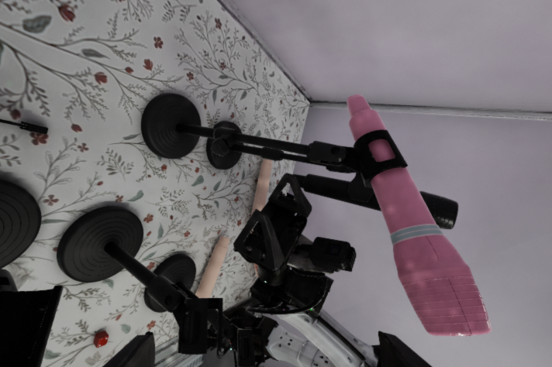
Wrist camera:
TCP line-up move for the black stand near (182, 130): 13.2 cm left, 3.9 cm up
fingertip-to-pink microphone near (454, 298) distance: 14.3 cm
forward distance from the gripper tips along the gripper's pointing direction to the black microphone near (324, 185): 29.3 cm
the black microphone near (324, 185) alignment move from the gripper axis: 10.1 cm right, 4.4 cm down
